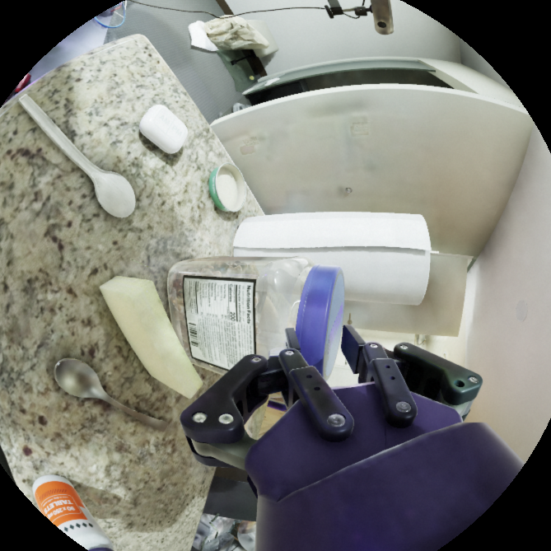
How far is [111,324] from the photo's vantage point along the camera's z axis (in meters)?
0.158

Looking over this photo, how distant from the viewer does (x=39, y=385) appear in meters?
0.082

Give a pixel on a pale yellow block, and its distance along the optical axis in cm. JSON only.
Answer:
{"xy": [136, 315], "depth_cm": 12.8}

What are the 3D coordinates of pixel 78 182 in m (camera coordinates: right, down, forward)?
(-0.163, -0.082, 0.118)

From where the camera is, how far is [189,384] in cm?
16.7

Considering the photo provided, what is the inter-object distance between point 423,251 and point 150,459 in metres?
0.431

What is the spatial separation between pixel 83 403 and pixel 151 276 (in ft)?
0.489

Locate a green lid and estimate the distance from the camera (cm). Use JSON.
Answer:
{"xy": [226, 179], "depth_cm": 30.3}

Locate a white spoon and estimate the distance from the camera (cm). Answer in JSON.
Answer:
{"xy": [115, 198], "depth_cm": 14.5}

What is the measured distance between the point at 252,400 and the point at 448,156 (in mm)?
1769

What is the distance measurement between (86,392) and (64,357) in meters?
0.039

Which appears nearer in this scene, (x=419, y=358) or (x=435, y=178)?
(x=419, y=358)

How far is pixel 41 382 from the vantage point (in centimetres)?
8.5

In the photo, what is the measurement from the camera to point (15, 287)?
7.5cm

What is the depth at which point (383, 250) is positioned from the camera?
9.80 inches

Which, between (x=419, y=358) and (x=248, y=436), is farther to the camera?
(x=419, y=358)

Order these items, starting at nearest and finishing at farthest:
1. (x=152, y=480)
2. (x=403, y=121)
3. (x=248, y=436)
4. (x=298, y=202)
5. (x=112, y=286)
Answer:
(x=248, y=436) < (x=112, y=286) < (x=152, y=480) < (x=403, y=121) < (x=298, y=202)

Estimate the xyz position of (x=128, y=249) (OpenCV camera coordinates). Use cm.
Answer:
(-14.0, -2.6, 17.5)

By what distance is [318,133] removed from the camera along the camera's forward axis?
49.53 inches

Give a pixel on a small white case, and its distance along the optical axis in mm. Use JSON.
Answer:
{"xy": [171, 131], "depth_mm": 179}

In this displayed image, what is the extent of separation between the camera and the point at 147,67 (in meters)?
0.142
